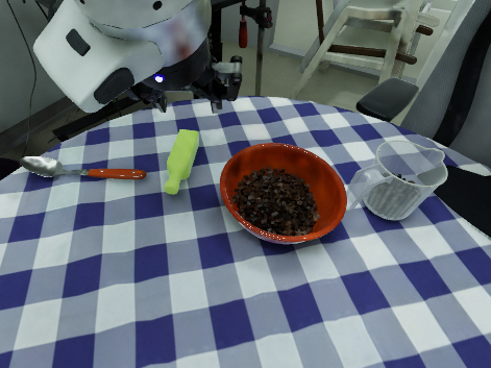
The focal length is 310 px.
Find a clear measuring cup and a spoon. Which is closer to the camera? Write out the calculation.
Clear measuring cup: pixel (401, 156), depth ~ 43.8 cm
Spoon: pixel (47, 170), depth ~ 49.0 cm
Compare the depths: 43.8 < 49.0
Answer: clear measuring cup
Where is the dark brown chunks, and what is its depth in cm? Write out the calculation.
Location: (289, 218)
Edge pixels: (239, 181), (315, 222)
Span in the image = sqrt((315 - 239)**2 + (222 - 181)**2) = 86 px
Physical span ~ 11.7 cm
Distance from the camera = focal length * physical span / span in the image = 310 * 11.7 / 86 = 42.2 cm
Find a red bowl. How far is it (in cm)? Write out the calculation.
Location: (333, 209)
Edge pixels: (221, 193), (345, 193)
Span in the image = 345 - 221 = 124 px
Physical span ~ 16.0 cm
Distance from the camera = focal length * physical span / span in the image = 310 * 16.0 / 124 = 40.0 cm
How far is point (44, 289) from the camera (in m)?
0.360
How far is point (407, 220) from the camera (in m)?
0.433
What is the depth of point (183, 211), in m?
0.442
